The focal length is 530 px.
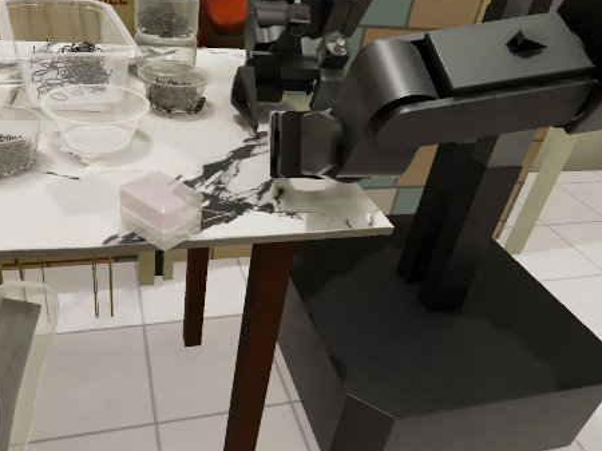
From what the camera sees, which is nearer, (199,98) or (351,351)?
(199,98)

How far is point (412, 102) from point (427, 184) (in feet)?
2.560

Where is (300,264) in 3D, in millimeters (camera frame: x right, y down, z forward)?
(-3, 89, 1221)

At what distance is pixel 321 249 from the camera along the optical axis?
4.215 feet

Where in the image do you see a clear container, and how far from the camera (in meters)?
(178,8), 0.728 meters

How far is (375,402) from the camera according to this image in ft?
3.057

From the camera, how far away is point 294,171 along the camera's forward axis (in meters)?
0.520

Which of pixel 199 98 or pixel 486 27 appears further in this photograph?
pixel 199 98

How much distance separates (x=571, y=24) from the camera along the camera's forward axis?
0.403 meters

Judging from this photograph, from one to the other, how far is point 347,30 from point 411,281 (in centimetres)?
57.4

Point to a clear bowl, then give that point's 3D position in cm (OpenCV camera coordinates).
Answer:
(98, 110), at (-25.1, -14.3, 62.8)

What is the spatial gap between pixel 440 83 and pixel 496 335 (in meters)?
0.870

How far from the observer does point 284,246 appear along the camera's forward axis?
622mm

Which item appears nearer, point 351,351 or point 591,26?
point 591,26

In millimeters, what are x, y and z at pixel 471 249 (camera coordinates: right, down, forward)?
(337, 47, 1084)

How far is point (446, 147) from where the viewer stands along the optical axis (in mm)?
1069

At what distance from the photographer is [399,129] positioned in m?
0.385

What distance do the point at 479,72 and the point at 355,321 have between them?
77.6 centimetres

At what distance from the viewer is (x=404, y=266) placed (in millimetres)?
1233
